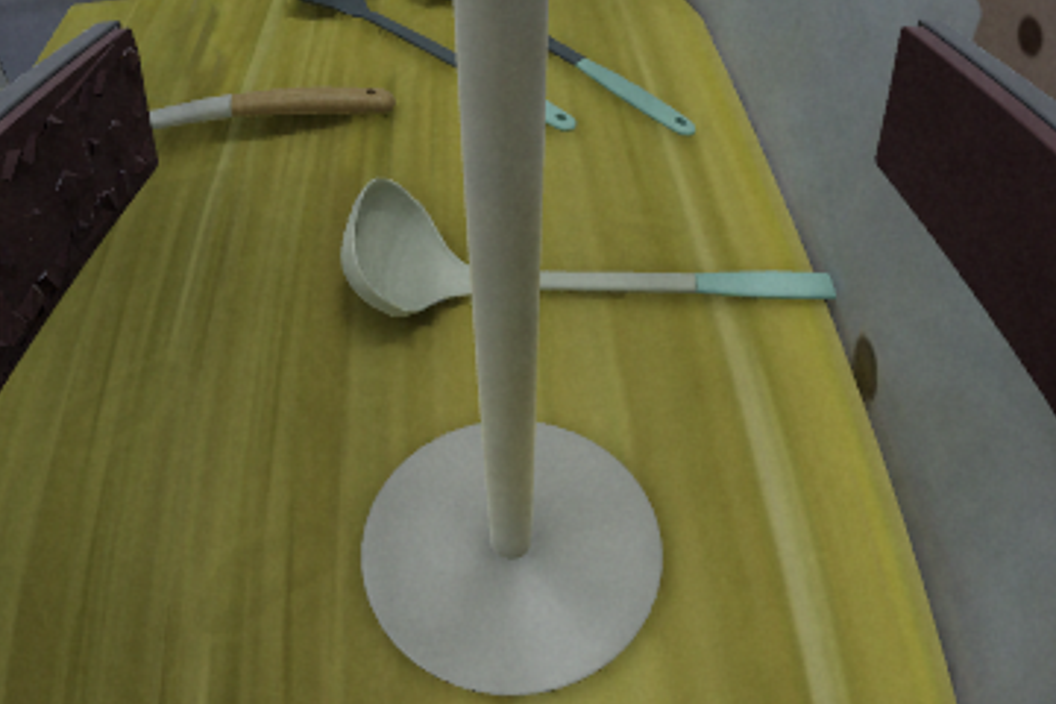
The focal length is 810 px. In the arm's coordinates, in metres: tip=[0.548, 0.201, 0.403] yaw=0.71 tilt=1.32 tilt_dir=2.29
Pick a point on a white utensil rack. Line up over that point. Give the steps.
White utensil rack: pixel (520, 573)
Spot straight below the gripper: (520, 678)
Gap right in the picture ≈ 0.000 m
Gap up in the picture ≈ 0.048 m
Picture right, in the arm's axes = (cos(yaw), sin(yaw)) = (cos(0.71), sin(0.71)) = (0.758, 0.652)
Picture up, in the arm's axes = (-sin(yaw), cos(yaw)) = (-0.652, 0.758)
Move = gap right * picture right + gap up * picture up = 0.000 * (0.758, 0.652) + 0.048 * (-0.652, 0.758) = (-0.031, 0.036) m
New position = tip + move = (0.548, 0.201) + (-0.031, 0.036) = (0.517, 0.237) m
Length of the move = sqrt((-0.031)^2 + 0.036^2) = 0.048 m
Already lined up (within 0.02 m)? 0.048 >= 0.02, so no
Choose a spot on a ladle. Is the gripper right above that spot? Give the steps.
Ladle: pixel (415, 268)
Spot straight below the gripper: (520, 678)
Gap right in the picture ≈ -0.061 m
Gap up in the picture ≈ 0.239 m
Picture right, in the arm's axes = (cos(yaw), sin(yaw)) = (cos(0.71), sin(0.71)) = (0.758, 0.652)
Picture up, in the arm's axes = (-sin(yaw), cos(yaw)) = (-0.652, 0.758)
Move = gap right * picture right + gap up * picture up = -0.061 * (0.758, 0.652) + 0.239 * (-0.652, 0.758) = (-0.202, 0.141) m
New position = tip + move = (0.548, 0.201) + (-0.202, 0.141) = (0.346, 0.342) m
Length of the move = sqrt((-0.202)^2 + 0.141^2) = 0.246 m
Lined up (within 0.02 m)? 0.246 >= 0.02, so no
